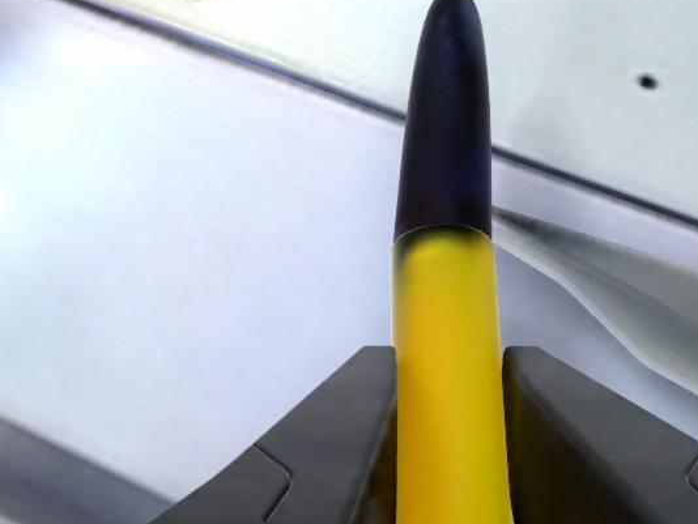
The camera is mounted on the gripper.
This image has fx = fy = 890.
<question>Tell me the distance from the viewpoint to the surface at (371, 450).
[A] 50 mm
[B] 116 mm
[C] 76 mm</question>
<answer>C</answer>
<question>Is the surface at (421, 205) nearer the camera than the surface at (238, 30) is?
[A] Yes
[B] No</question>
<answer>A</answer>
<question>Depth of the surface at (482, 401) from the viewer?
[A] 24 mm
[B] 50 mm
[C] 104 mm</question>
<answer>C</answer>
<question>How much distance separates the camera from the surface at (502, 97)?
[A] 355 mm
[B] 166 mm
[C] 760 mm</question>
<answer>B</answer>
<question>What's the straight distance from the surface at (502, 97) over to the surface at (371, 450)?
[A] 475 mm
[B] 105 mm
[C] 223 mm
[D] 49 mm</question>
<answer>B</answer>
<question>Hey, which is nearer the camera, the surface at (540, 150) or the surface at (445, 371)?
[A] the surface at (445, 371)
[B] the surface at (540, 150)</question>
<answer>A</answer>
